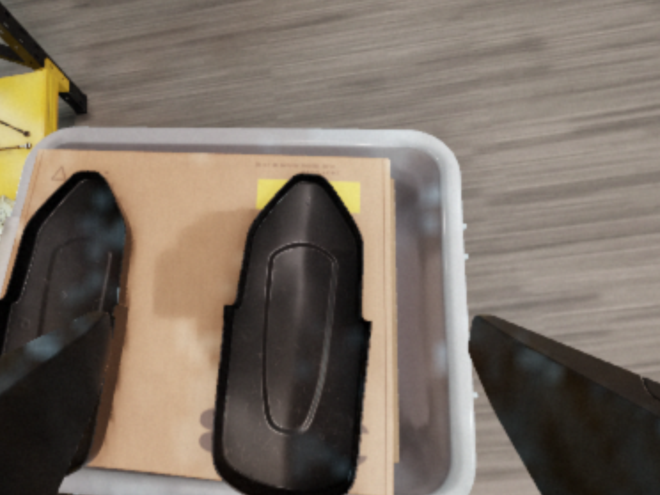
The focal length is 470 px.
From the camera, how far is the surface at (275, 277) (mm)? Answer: 502 millimeters
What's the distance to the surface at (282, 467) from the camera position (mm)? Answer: 456 millimeters
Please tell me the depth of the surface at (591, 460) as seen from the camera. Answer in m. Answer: 0.086 meters
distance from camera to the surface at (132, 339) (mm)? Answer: 480 millimeters
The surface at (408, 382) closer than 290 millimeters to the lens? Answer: no
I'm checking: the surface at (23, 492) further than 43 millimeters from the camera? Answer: yes
